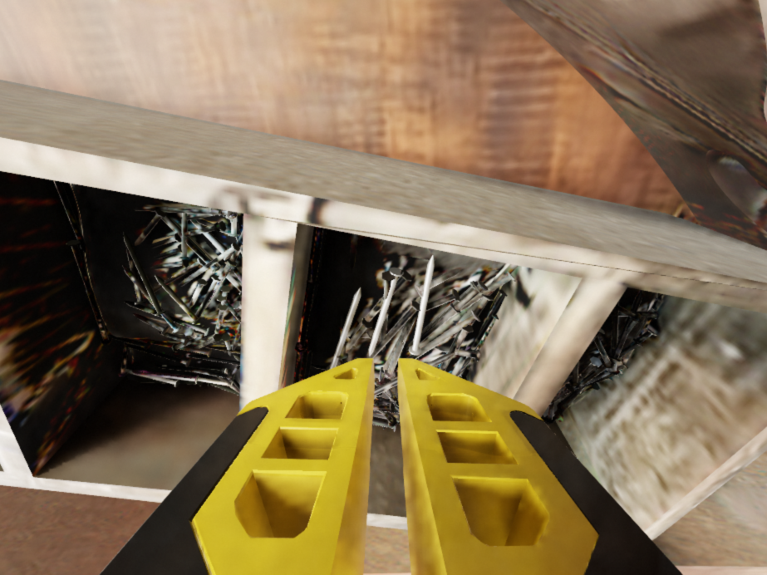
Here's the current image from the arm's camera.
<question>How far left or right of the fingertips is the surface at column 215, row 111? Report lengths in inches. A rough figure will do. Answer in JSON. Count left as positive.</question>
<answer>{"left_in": 3}</answer>
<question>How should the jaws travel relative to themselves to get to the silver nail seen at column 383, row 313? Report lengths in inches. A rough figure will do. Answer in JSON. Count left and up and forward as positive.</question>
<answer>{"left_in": 0, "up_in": 0, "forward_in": 1}</answer>
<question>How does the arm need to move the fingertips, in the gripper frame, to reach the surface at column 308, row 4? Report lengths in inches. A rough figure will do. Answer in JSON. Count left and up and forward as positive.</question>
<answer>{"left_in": 1, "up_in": 4, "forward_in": 4}</answer>
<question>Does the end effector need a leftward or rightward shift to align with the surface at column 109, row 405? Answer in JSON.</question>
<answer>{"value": "left"}</answer>
